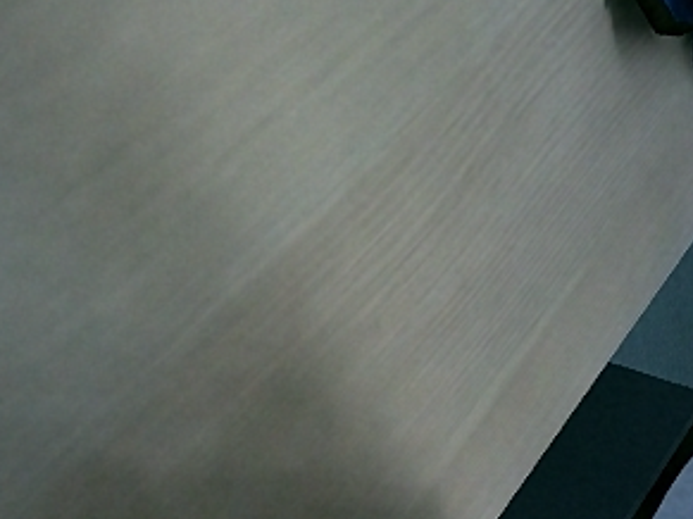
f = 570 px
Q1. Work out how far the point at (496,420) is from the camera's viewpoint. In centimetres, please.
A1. It's about 21 centimetres away.

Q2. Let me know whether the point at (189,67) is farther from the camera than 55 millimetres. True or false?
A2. true

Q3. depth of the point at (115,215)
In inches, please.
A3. Close to 4 inches.

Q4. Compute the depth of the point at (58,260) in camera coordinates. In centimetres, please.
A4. 10 centimetres or so.

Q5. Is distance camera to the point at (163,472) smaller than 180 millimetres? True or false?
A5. true

